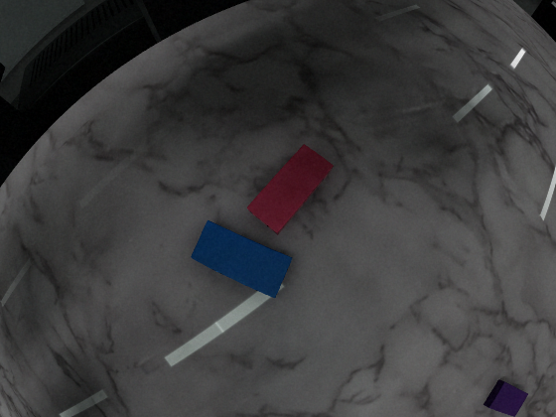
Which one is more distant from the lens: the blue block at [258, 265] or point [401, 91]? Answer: Point [401, 91].
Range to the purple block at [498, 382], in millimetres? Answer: Approx. 85 millimeters.
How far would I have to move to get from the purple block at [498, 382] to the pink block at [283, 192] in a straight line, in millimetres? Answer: Approx. 184 millimeters.
